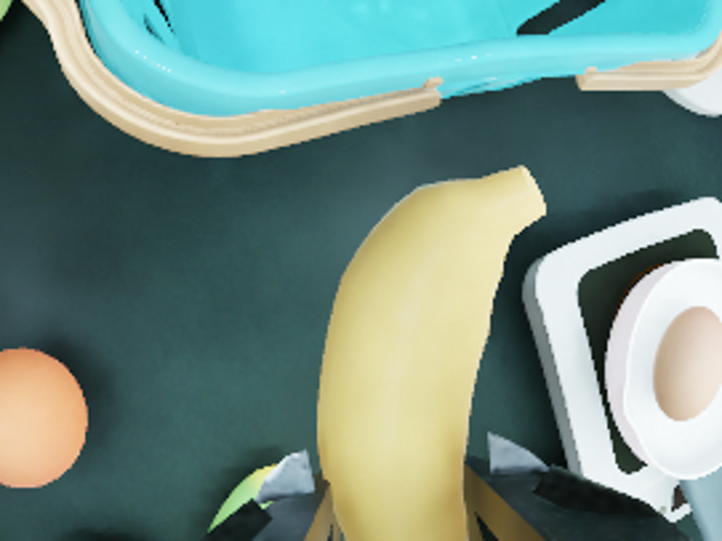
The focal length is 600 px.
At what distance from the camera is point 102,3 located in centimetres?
14.4

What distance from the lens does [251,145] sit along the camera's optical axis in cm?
16.5

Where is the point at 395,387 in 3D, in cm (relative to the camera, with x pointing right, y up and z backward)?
(0.7, -2.2, -11.1)

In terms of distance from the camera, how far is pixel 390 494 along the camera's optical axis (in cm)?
11.1

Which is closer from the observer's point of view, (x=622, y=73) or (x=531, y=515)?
(x=531, y=515)

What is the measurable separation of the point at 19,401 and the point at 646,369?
11.59 inches

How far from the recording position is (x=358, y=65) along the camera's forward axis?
161 mm

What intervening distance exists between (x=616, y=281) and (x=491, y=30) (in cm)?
15.6

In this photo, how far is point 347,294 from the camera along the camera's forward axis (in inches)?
4.67

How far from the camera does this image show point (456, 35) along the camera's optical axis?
1.037 ft

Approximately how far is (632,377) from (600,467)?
1.98 inches

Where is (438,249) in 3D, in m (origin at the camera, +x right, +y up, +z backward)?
(0.014, 0.004, -0.111)

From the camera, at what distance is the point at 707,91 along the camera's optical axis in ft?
1.164

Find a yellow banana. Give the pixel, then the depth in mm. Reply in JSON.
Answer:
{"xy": [400, 371], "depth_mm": 111}

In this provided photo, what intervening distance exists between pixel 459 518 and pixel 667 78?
177 mm

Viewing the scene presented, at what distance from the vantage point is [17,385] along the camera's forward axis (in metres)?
0.201

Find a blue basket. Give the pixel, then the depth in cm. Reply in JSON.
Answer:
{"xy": [350, 49], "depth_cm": 29.9}
